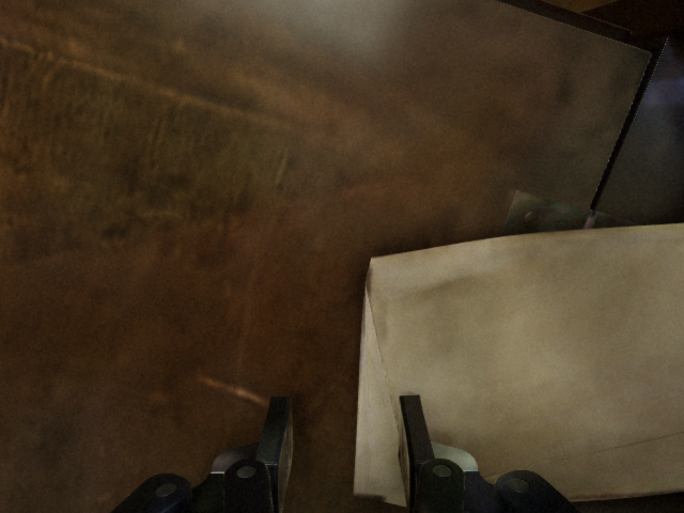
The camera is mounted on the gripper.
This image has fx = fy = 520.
Check whether the distance from the camera to pixel <75, 173> is below 40 cm. Return a boolean. true
Check whether the distance from the camera to pixel <170, 31> is below 30 cm. Return a boolean. true
Check whether the distance from the camera to pixel <185, 330> is below 30 cm. Return a boolean. true
Check whether the distance from the camera to pixel <621, 424> is below 40 cm. Return a boolean. true
